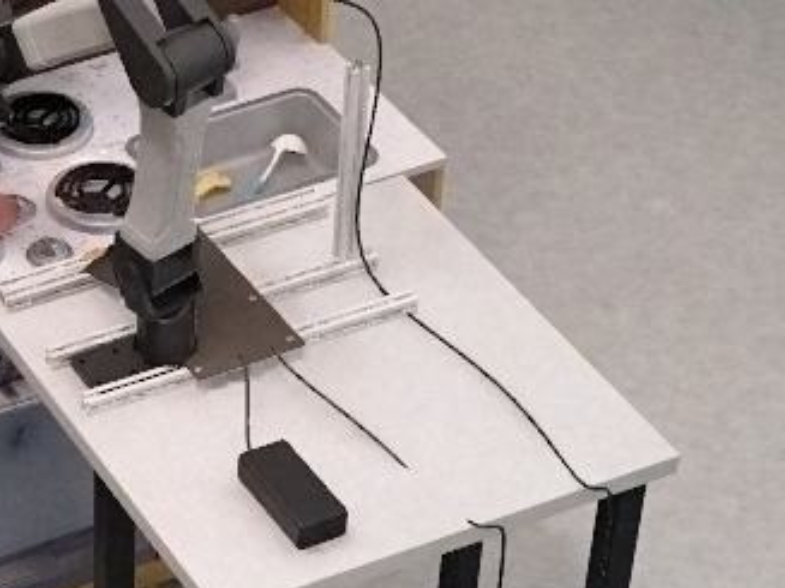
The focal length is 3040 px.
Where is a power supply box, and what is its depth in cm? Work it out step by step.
Pixel: (303, 505)
Endpoints: (269, 514), (316, 474)
Span in the image = √((316 − 269)² + (514 − 474)²) = 62 px
Real span ≈ 6.4 cm
Depth = focal length × real span ÷ span in the image = 3040 × 6.4 ÷ 62 = 313.8 cm
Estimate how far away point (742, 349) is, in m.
4.319
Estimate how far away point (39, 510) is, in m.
3.710
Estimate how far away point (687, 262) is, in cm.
446.9
